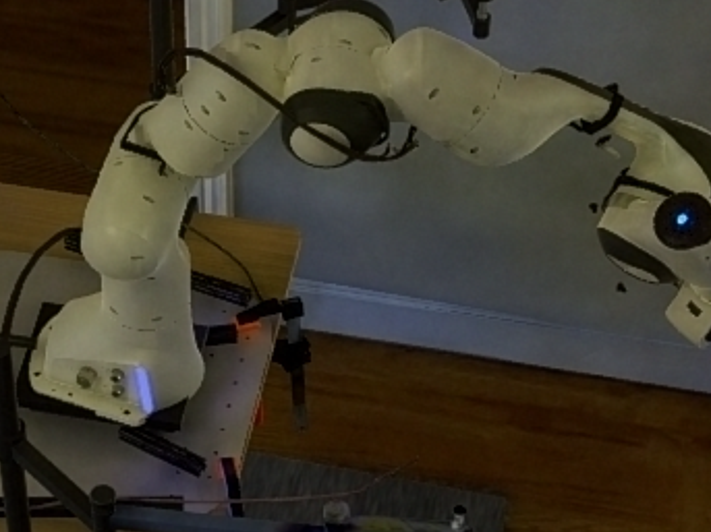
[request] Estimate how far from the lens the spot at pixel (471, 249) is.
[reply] 4.48 meters
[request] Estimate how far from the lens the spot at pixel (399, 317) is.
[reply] 4.62 meters
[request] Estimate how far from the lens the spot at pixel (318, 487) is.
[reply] 4.45 meters
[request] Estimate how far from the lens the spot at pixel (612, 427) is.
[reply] 4.56 meters
